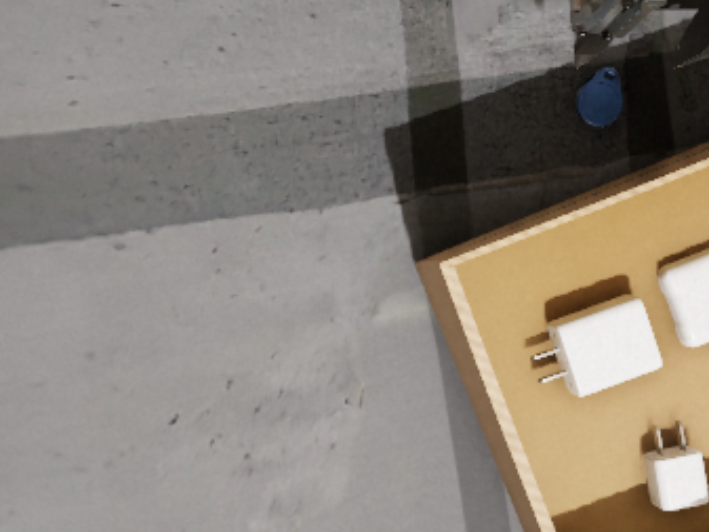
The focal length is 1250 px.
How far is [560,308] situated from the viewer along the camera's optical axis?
26.50 inches

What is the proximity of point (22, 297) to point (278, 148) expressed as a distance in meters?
0.152

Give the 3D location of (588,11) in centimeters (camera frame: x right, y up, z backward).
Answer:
(10.0, 10.9, -52.9)

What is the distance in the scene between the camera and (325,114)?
659 millimetres

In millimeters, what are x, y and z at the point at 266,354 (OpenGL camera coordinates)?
(-46, -46, -661)

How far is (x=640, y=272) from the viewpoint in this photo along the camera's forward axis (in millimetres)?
677

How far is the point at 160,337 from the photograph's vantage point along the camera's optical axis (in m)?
0.655

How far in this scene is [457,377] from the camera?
0.678m

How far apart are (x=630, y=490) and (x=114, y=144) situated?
33.2 centimetres

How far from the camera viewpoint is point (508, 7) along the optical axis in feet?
2.195

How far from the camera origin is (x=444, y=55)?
2.180 feet

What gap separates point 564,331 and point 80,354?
0.250 metres

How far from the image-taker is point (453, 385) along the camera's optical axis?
26.68 inches

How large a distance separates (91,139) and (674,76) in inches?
12.45
